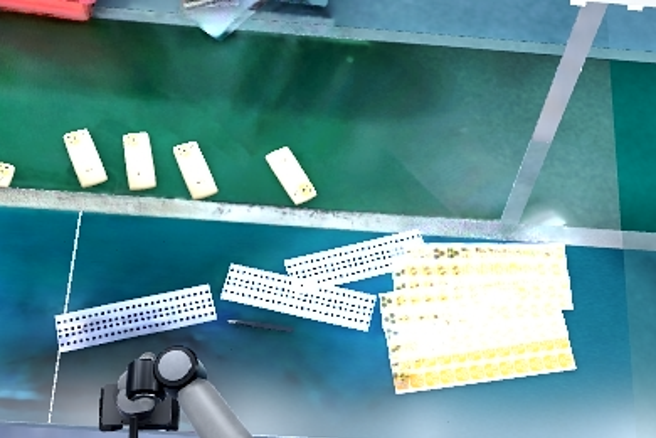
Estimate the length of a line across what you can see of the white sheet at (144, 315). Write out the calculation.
Physical span ≈ 29.9 cm
Opposite edges: (57, 334), (212, 301)
Span in the image = √((212 - 57)² + (334 - 301)²) = 158 px
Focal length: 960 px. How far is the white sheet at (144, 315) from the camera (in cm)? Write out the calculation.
Distance = focal length × physical span / span in the image = 960 × 29.9 / 158 = 181.7 cm
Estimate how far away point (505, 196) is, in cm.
204.8
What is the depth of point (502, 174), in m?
2.068
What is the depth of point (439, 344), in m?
1.894
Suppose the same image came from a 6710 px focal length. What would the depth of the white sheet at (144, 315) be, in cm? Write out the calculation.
Distance = focal length × physical span / span in the image = 6710 × 29.9 / 158 = 1269.8 cm
